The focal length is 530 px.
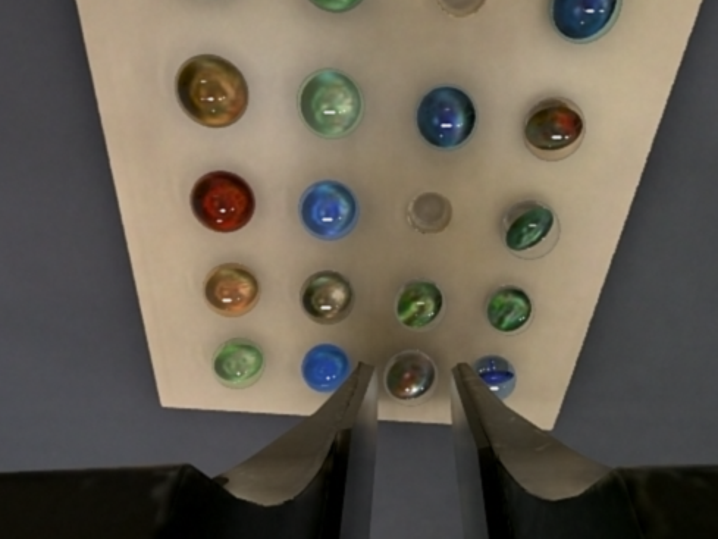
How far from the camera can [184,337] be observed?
6.11 inches

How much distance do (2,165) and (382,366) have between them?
0.108 metres

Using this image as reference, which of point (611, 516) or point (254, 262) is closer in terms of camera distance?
point (611, 516)

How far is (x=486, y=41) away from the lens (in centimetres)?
10.9

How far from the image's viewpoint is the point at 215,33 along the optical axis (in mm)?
115

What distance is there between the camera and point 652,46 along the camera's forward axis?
0.106 metres

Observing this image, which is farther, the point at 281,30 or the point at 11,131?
the point at 11,131

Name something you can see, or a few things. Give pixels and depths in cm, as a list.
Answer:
- brown red marble [560,128]: 10.6 cm
- copper marble [226,292]: 13.4 cm
- green marble [541,229]: 11.7 cm
- dark blue marble [439,131]: 10.9 cm

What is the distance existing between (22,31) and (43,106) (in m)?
0.016

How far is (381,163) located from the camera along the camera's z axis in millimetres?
125

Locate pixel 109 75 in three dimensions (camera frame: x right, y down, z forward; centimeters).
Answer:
(-5.1, -4.0, 12.1)

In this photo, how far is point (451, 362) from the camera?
0.153 metres

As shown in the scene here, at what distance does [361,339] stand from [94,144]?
8.2 centimetres

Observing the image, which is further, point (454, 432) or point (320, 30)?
point (454, 432)

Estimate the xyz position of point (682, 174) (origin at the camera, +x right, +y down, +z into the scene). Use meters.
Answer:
(0.083, -0.024, 0.126)

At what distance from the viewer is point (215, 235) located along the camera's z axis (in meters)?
0.138

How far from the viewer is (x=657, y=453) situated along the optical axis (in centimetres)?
17.6
